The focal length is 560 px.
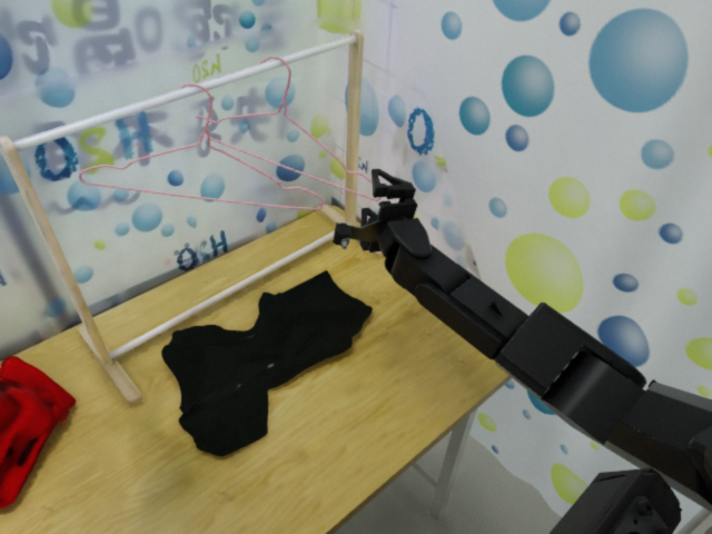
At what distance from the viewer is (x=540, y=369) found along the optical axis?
29.23 inches

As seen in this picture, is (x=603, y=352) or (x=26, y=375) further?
(x=26, y=375)

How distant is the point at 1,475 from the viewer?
0.809m

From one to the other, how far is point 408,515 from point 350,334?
0.776 metres

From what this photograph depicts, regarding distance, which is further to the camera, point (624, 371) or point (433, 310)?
point (433, 310)

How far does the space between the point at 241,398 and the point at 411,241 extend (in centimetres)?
38.5

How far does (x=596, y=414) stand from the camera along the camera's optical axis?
2.305ft

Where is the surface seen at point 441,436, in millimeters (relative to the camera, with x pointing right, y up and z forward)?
(141, -280, 929)

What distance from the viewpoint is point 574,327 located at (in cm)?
74.9

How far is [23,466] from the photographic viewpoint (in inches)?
32.68

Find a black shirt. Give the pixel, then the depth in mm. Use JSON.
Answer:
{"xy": [315, 313], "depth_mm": 1086}

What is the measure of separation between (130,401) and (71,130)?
1.460 ft

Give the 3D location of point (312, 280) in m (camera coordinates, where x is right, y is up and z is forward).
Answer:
(-0.090, -0.028, 1.150)

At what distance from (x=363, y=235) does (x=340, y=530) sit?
38.78 inches

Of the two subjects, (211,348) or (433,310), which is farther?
(211,348)

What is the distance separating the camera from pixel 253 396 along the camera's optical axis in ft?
3.103

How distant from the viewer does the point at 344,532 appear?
152.1 centimetres

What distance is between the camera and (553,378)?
73.5cm
